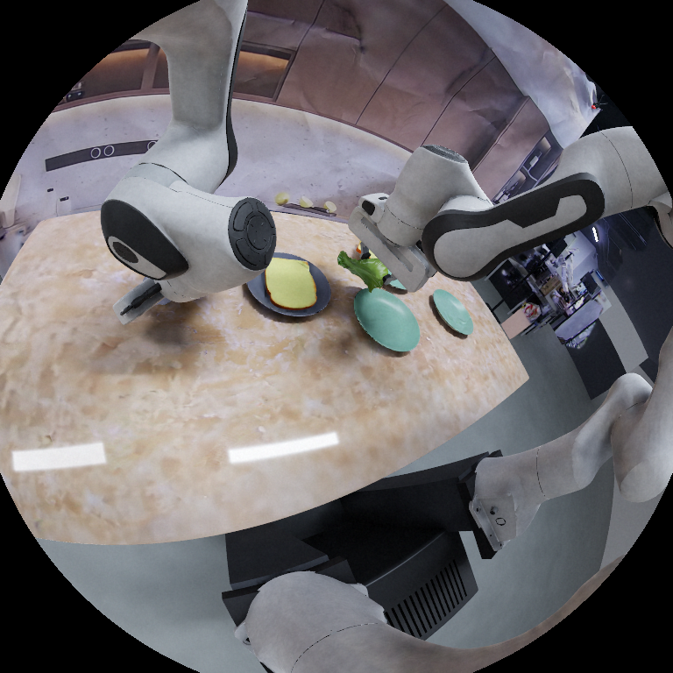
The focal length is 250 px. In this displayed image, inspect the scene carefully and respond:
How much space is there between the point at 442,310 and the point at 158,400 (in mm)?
737

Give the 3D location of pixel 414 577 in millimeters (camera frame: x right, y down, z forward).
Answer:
(159, 496, 324)

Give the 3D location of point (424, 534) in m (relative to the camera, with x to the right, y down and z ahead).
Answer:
(0.208, 0.466, 0.435)

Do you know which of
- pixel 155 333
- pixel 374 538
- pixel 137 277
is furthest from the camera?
pixel 374 538

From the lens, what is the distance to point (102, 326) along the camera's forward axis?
281 mm

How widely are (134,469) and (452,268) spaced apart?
0.477 metres

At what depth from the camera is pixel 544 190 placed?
0.542 ft

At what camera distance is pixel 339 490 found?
317mm

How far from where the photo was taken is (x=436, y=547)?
15.04 inches

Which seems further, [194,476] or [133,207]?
[194,476]

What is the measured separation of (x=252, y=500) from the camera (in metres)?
0.263

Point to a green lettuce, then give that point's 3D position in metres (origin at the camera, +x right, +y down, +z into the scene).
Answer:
[366, 270], at (0.063, -0.137, 0.504)

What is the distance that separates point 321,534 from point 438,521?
0.480 m

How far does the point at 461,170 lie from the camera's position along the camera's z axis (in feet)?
0.856

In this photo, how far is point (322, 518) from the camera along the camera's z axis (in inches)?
30.09

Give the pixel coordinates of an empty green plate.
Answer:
[390, 320]

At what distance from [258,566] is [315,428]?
24.2cm

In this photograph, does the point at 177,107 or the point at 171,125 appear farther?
the point at 171,125

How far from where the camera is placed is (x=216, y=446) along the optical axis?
28.3 cm
